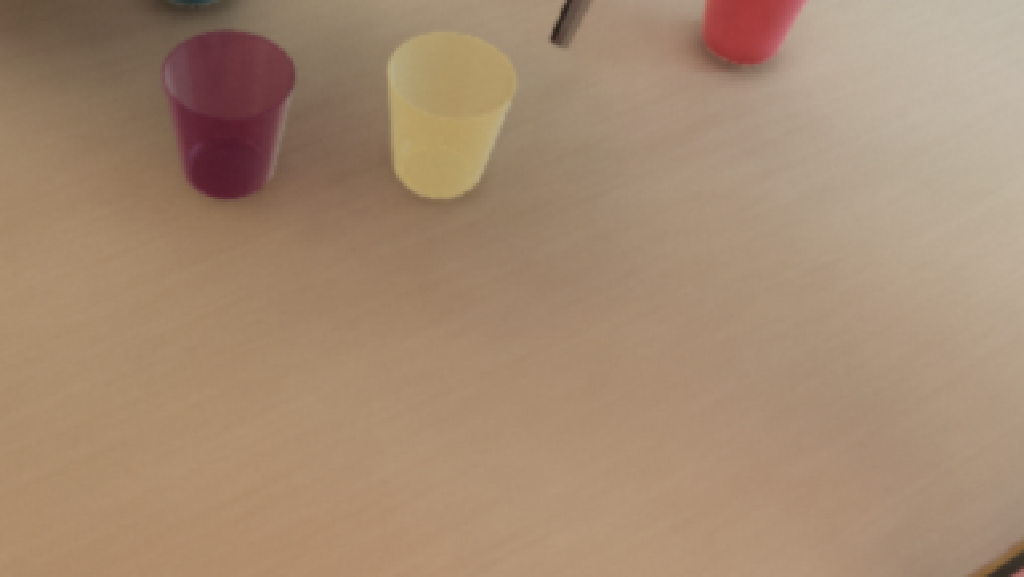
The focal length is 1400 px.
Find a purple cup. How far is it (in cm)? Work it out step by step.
Pixel: (240, 147)
Edges: (228, 29), (228, 198)
Apparent size = 198 - 29 = 169 px
True size ≈ 10.2 cm
Depth = focal length * true size / apparent size = 1400 * 10.2 / 169 = 84.5 cm
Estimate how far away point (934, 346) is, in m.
0.829
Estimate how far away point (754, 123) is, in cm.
95.1
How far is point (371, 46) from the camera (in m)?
0.969
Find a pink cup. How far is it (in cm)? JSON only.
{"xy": [746, 11], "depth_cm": 94.7}
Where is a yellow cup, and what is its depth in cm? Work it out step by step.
Pixel: (464, 81)
Edges: (452, 32), (452, 198)
Apparent size = 198 - 32 = 166 px
True size ≈ 10.2 cm
Depth = focal length * true size / apparent size = 1400 * 10.2 / 166 = 86.0 cm
